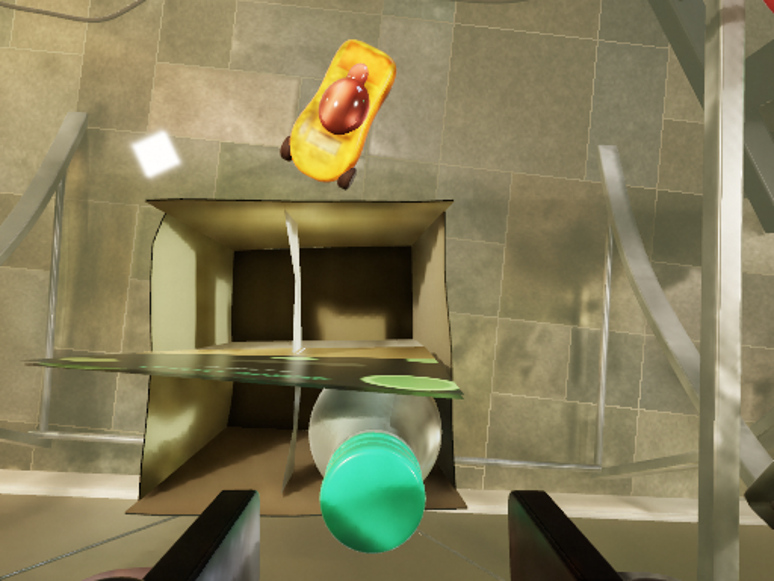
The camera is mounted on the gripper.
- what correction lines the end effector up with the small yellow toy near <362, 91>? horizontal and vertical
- Left by 1.3 cm and up by 15.8 cm.
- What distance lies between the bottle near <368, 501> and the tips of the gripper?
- 1.5 cm.
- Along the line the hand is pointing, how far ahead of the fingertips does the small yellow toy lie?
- 15.8 cm.
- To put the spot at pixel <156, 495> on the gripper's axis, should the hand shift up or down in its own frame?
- Down.
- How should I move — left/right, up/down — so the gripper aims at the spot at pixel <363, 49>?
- Left by 1.2 cm and up by 18.4 cm.
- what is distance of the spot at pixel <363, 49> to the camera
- 27.2 cm.
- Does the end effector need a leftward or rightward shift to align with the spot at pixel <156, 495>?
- Left.
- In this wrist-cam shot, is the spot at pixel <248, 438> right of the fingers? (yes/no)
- No.
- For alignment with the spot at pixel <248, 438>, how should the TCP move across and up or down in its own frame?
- Left by 7.1 cm and down by 2.4 cm.
